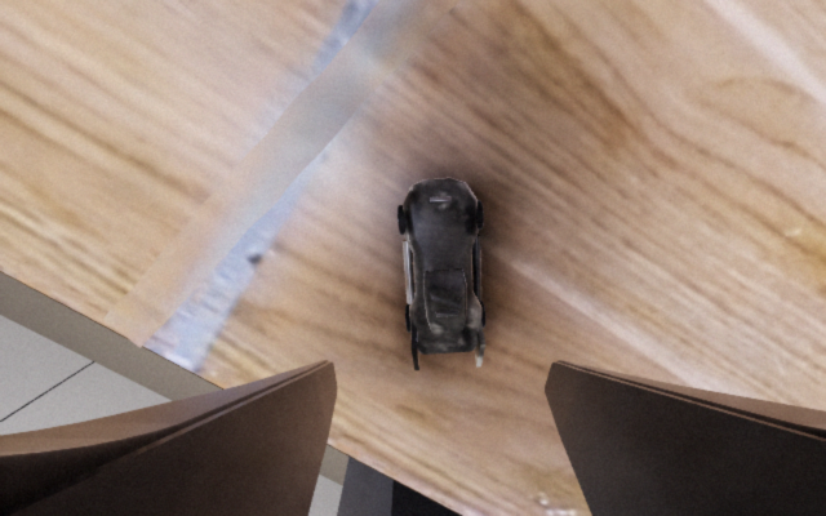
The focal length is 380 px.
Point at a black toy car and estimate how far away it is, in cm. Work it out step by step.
Pixel: (449, 312)
Endpoints: (440, 178), (442, 353)
Apparent span = sqrt((442 - 440)^2 + (353 - 178)^2) = 175 px
Actual span ≈ 6.3 cm
Distance from the camera = focal length * actual span / apparent span = 380 * 6.3 / 175 = 13.7 cm
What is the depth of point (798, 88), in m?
0.131
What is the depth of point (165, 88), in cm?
13.0
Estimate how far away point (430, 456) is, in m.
0.168
